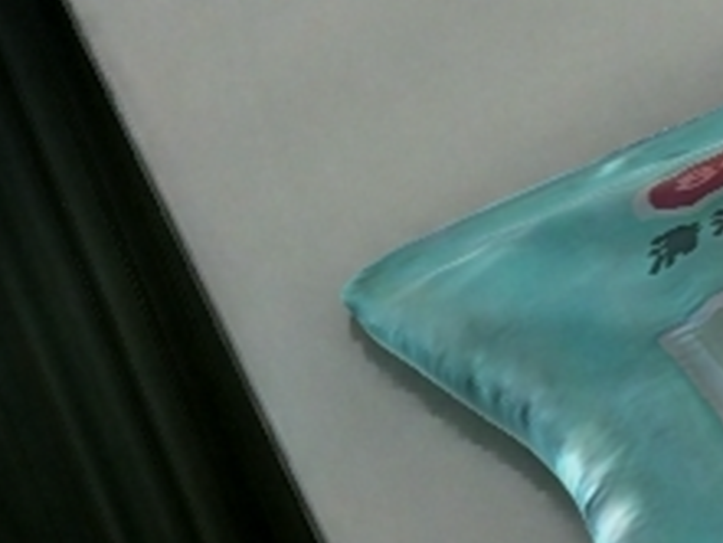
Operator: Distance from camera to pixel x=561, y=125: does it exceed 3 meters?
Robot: No
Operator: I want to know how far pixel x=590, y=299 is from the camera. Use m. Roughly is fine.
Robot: 1.5 meters
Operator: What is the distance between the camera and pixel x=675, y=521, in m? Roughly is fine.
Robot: 1.4 meters
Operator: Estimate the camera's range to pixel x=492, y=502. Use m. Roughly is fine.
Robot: 1.5 meters
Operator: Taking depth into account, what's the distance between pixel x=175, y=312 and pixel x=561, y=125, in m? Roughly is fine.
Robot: 1.0 meters
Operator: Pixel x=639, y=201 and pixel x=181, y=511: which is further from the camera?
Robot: Pixel x=181, y=511
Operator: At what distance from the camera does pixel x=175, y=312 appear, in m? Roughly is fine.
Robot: 2.6 meters
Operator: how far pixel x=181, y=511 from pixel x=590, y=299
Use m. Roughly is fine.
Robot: 1.2 meters
